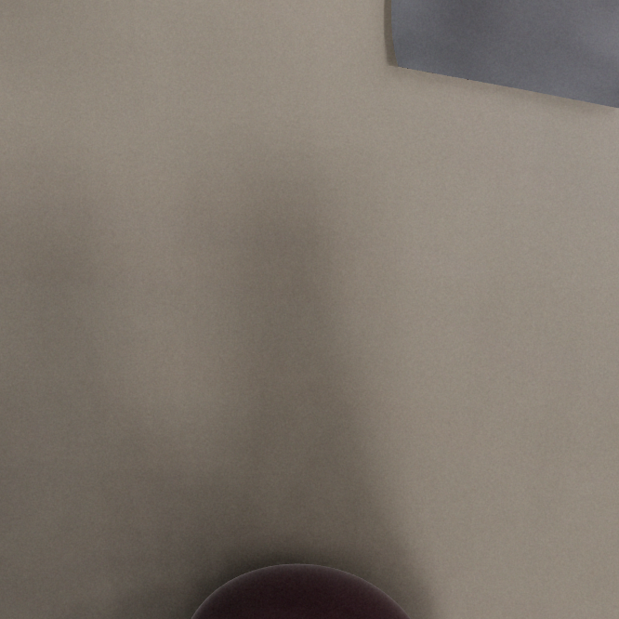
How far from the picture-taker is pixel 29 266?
0.139 meters

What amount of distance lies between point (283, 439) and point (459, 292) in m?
0.046

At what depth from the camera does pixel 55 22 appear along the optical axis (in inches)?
4.84

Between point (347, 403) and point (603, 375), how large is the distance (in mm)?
50

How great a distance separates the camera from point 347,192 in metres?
0.134

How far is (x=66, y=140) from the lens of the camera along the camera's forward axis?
130mm

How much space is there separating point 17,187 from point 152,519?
7.4 cm

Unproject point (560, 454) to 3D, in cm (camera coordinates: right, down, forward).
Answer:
(5.1, 2.9, 15.4)

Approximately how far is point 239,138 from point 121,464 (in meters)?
0.071

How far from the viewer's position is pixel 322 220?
13.6cm

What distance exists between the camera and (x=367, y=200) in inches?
5.28

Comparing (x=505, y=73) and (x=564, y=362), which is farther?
(x=564, y=362)

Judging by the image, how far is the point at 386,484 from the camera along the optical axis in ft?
0.516

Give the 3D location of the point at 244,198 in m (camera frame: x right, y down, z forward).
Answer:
(-0.012, -0.020, 0.134)

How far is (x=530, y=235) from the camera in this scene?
0.136 metres

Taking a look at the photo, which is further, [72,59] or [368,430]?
[368,430]

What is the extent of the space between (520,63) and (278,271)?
0.181 ft

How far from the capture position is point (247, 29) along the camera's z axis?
123 mm

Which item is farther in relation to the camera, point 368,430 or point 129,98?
point 368,430

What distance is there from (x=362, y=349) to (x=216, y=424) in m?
0.033

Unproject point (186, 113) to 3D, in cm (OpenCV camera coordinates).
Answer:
(-2.1, -3.4, 12.8)
